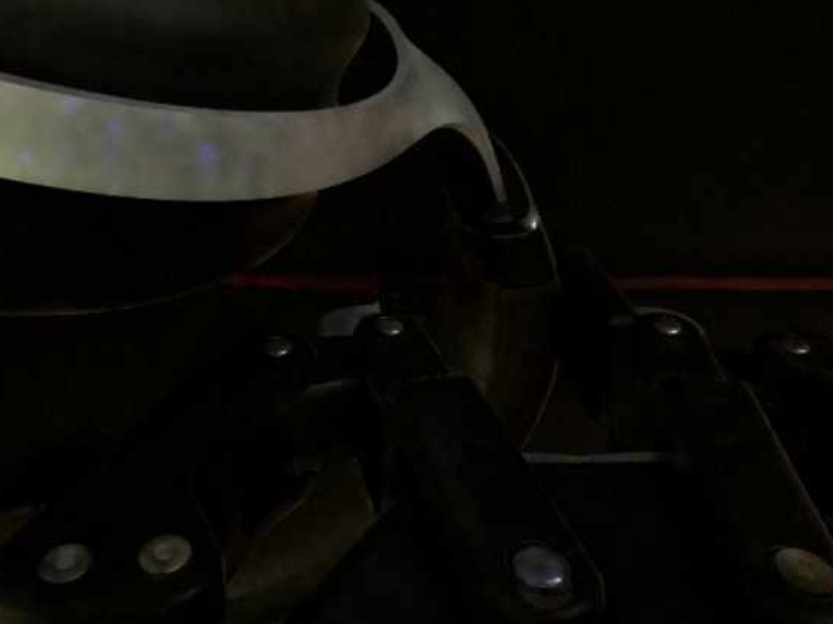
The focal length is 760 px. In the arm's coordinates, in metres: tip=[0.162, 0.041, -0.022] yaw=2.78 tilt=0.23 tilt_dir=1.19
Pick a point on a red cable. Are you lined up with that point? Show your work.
Red cable: at (829, 283)
Where the gripper would land: (465, 233)
Gap right in the picture ≈ 0.106 m
Gap up in the picture ≈ -0.023 m
Picture right, in the arm's axes = (cos(yaw), sin(yaw)) = (cos(2.78), sin(2.78)) = (-0.935, 0.354)
Picture up, in the arm's axes = (-sin(yaw), cos(yaw)) = (-0.354, -0.935)
Move = gap right × picture right + gap up × picture up = 0.106 × (-0.935, 0.354) + (-0.023) × (-0.354, -0.935) = (-0.091, 0.059) m
New position = tip + move = (0.162, 0.041) + (-0.091, 0.059) = (0.071, 0.100) m
Length of the move = √((-0.091)² + 0.059²) = 0.108 m
Lined up (within 0.02 m)? 0.108 ≥ 0.02, so no
